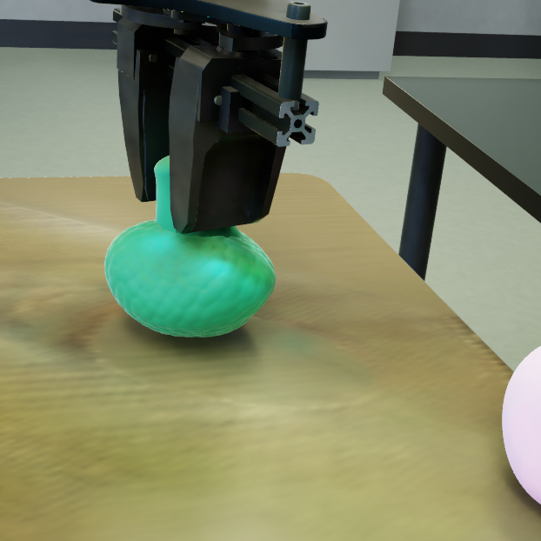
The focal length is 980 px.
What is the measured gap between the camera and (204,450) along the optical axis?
0.238 m

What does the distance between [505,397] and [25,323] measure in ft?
0.463

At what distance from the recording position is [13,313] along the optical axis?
0.294 metres

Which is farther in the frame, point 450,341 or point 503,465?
point 450,341

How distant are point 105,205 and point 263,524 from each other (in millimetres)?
192

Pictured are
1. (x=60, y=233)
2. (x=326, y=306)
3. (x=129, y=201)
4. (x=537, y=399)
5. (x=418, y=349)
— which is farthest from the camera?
(x=129, y=201)

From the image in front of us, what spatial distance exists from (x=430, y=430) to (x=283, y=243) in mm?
123

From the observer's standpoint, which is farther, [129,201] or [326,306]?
[129,201]

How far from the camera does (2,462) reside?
0.749ft

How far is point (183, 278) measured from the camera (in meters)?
0.261

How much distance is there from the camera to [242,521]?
0.707ft

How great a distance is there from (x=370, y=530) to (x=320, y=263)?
143 mm

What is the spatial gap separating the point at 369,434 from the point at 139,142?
100 millimetres

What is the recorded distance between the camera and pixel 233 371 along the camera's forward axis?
274 mm

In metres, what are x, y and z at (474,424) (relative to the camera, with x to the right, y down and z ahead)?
(0.054, 0.041, 0.259)

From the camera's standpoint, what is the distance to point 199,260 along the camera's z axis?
26.2 cm

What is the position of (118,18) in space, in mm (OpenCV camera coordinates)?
(-44, -74, 291)

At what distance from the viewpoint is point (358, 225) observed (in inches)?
15.02

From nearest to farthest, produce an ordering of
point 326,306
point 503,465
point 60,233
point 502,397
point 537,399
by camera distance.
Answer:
point 537,399 → point 503,465 → point 502,397 → point 326,306 → point 60,233

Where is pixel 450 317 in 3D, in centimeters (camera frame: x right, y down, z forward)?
(5.8, 1.5, 31.5)

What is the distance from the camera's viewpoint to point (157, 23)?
0.248 m

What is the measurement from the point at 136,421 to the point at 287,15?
0.106 m

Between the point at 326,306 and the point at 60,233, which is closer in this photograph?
the point at 326,306
